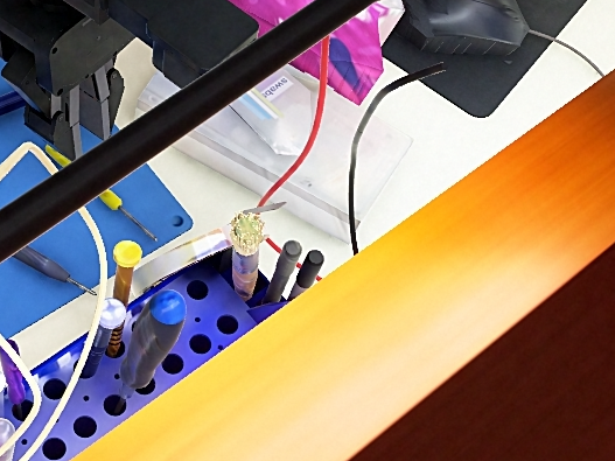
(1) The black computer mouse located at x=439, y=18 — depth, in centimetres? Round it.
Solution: Approximately 92cm.
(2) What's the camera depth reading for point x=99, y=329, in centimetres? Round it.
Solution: Approximately 61cm.
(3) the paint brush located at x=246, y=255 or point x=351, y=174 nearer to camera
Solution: The paint brush located at x=246, y=255.
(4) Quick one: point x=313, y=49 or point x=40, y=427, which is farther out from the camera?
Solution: Point x=313, y=49.
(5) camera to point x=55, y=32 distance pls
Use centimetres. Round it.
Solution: Approximately 67cm.
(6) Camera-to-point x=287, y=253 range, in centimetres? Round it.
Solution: Approximately 62cm.
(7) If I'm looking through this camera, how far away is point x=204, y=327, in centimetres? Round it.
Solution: Approximately 69cm.
